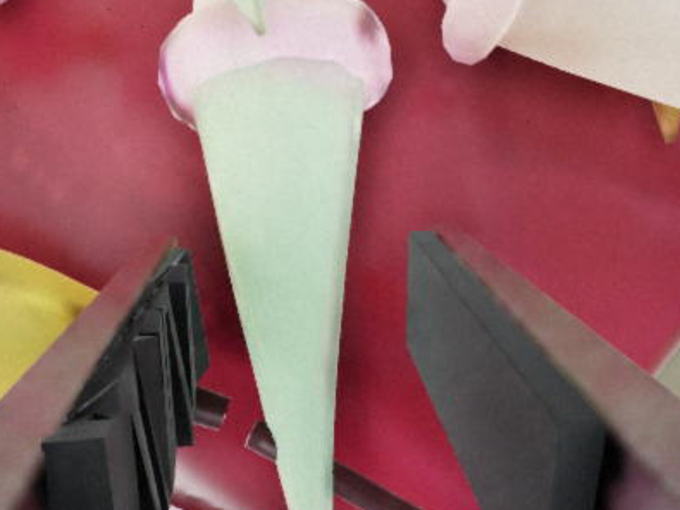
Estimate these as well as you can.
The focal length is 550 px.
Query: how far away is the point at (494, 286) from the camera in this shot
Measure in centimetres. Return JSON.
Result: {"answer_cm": 6.0}
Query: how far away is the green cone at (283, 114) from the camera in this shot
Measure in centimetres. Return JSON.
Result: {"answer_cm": 8.0}
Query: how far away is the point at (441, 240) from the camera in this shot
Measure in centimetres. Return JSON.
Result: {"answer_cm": 7.7}
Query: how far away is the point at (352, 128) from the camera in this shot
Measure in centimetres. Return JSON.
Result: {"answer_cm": 8.6}
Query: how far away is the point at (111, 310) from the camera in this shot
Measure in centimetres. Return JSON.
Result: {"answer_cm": 5.5}
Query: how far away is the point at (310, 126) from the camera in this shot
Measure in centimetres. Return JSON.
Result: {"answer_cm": 8.1}
